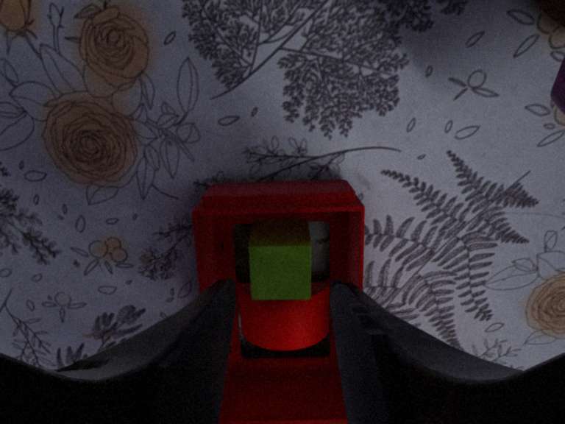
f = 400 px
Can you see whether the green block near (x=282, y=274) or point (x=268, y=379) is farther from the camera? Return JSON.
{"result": "point (x=268, y=379)"}
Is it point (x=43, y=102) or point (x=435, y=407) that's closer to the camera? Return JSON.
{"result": "point (x=435, y=407)"}
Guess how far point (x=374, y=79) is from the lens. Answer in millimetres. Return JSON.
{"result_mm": 157}
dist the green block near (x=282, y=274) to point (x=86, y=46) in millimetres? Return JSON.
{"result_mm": 117}
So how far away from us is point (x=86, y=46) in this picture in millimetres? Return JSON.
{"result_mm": 153}
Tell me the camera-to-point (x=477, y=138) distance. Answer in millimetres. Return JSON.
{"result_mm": 166}
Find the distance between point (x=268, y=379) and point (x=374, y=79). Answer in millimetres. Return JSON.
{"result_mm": 147}
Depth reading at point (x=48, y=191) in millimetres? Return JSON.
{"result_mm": 177}
